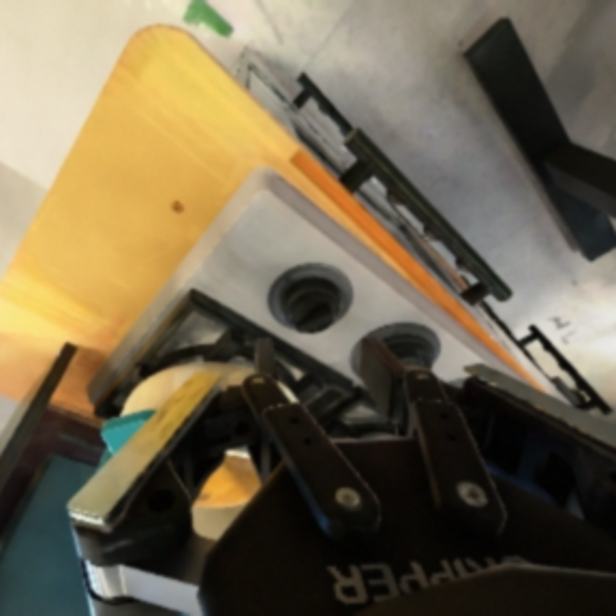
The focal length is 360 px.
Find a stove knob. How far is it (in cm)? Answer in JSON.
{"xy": [313, 311], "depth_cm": 19.5}
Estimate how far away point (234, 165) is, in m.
0.176
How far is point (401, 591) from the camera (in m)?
0.060
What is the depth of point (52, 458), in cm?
24.4
